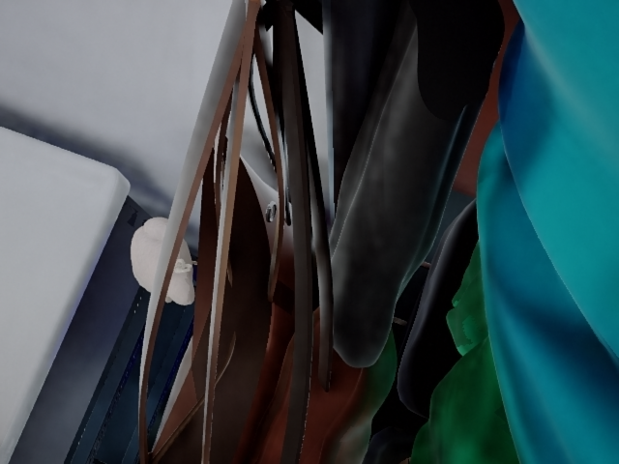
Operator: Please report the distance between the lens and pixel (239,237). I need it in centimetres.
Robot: Maybe 44.6 centimeters.
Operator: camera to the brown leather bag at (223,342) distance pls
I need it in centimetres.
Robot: That's 42.6 centimeters.
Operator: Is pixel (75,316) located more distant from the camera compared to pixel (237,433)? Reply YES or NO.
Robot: YES
